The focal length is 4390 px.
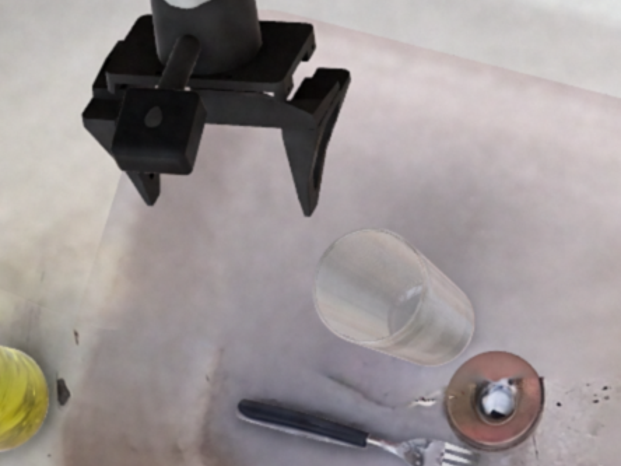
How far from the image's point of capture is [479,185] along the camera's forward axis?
2673 millimetres

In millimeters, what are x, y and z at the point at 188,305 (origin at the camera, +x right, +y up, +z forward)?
(-75, -45, 2699)

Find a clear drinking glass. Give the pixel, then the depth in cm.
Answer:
(357,280), 260.4 cm

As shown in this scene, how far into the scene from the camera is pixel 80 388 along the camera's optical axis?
8.630 feet

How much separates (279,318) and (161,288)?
3.02 inches

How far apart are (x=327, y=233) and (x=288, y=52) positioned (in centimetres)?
33.3

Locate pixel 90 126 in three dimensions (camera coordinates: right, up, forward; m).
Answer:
(-0.120, 0.058, 2.406)

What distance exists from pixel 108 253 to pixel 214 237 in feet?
0.30

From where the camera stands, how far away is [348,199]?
2.70 m

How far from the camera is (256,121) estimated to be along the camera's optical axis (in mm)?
2371

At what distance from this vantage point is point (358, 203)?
8.847ft

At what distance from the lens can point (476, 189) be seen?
2.67 m

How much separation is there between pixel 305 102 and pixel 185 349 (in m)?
0.37

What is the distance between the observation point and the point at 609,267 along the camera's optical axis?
264.1cm

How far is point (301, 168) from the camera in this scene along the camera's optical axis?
2.39 meters
